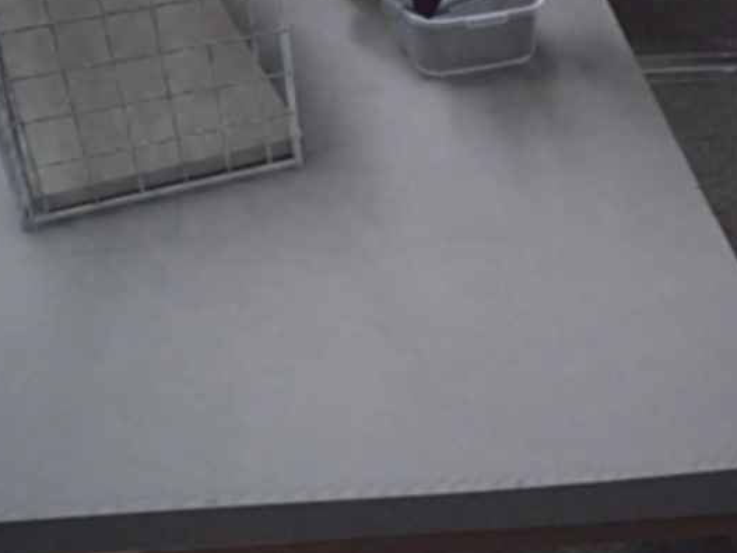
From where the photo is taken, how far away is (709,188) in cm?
169.3

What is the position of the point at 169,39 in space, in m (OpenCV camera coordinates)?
(-0.132, -0.157, 0.727)

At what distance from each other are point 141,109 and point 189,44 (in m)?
0.084

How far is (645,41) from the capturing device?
2080 mm

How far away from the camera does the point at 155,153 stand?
62.1cm

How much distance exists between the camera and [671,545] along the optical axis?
1185 millimetres

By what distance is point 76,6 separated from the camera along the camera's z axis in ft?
2.539

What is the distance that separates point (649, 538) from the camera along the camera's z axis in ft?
1.530

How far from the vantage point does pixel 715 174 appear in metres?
1.722

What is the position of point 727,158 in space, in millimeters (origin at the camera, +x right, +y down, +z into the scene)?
(582, -190, 1754)

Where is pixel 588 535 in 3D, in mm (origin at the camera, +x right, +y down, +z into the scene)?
(92, 109, 463)

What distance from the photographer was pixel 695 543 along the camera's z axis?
3.885 feet

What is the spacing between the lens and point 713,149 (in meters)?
1.778

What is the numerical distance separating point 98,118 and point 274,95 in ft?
0.344
